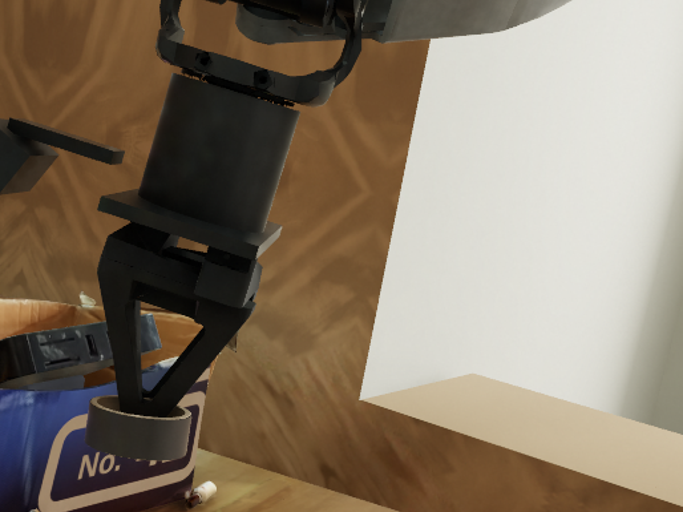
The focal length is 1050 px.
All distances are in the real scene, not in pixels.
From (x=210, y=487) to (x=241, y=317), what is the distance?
0.33 meters

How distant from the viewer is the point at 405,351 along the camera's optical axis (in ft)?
3.94

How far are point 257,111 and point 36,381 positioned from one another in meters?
0.27

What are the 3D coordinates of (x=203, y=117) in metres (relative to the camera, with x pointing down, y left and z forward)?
(-0.056, 0.055, 0.423)

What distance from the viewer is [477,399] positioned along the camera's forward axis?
1.22 meters

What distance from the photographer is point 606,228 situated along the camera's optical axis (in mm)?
2016

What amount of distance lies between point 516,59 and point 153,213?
0.98 metres

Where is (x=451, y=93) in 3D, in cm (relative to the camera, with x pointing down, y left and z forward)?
(-17.2, -11.5, 115.0)

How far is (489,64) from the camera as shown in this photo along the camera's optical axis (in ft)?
4.06

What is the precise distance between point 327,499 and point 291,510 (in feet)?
0.15

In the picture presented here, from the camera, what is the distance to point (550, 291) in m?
1.75

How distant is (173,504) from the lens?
27.74 inches

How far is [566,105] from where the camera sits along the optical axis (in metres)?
1.57

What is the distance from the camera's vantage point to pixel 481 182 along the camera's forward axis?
1308 mm

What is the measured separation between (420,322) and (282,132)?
805 mm

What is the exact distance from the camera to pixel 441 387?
4.080ft

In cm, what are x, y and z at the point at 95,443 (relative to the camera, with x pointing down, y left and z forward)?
(7.8, 10.3, 42.9)
